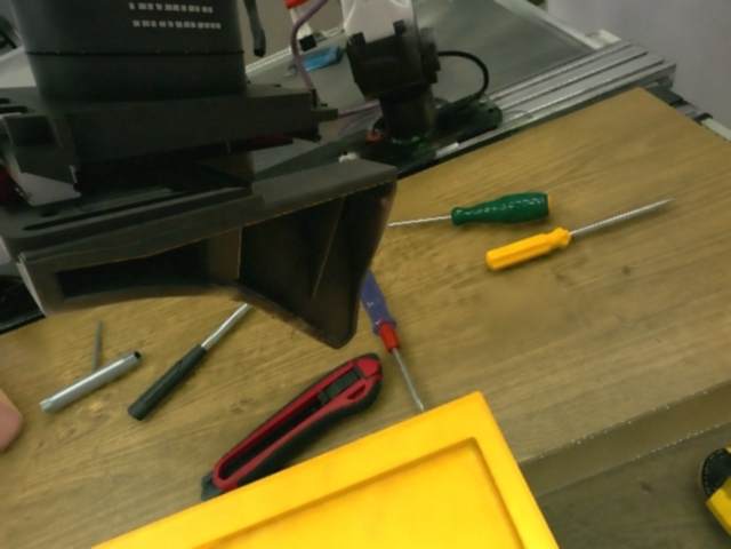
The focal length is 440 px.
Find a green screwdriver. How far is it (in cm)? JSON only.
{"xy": [520, 214], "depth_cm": 38.4}
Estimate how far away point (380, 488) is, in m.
0.148
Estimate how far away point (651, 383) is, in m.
0.279
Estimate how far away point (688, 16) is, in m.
0.451
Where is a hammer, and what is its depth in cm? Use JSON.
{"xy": [141, 404], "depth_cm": 38.7}
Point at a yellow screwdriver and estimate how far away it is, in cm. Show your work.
Pixel: (532, 245)
Opposite edges: (486, 263), (674, 199)
Span in the image = √((674 − 486)² + (263 − 199)²) = 199 px
Actual span ≈ 15.8 cm
Depth = focal length × actual span ÷ span in the image = 440 × 15.8 ÷ 199 = 34.9 cm
